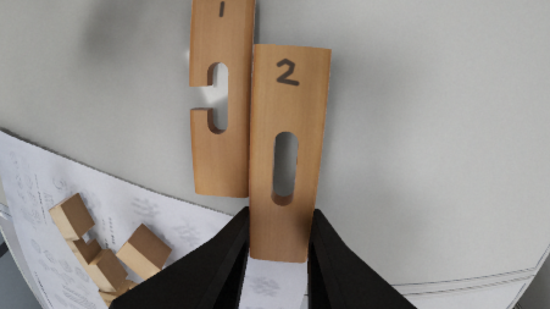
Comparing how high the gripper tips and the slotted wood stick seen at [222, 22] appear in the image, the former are lower.
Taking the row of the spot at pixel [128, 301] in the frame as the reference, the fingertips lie above it.
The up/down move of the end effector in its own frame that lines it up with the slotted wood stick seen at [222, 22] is 82 mm up.
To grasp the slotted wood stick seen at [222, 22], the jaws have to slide left.
